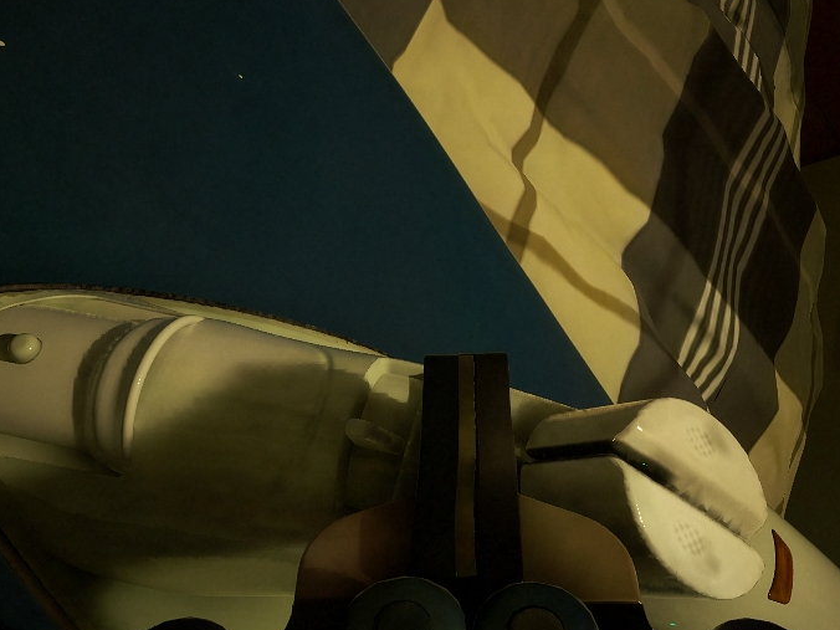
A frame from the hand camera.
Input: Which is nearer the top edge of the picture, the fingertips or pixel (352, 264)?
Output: Pixel (352, 264)
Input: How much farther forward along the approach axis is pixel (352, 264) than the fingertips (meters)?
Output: Approximately 0.123 meters
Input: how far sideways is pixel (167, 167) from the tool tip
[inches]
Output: Left 2.8 inches
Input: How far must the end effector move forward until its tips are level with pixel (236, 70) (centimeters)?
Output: Approximately 14.0 centimeters
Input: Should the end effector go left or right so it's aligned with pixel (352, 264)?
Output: Left
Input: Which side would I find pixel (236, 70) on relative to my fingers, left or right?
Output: Left
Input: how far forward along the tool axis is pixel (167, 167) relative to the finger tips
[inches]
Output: Approximately 4.1 inches
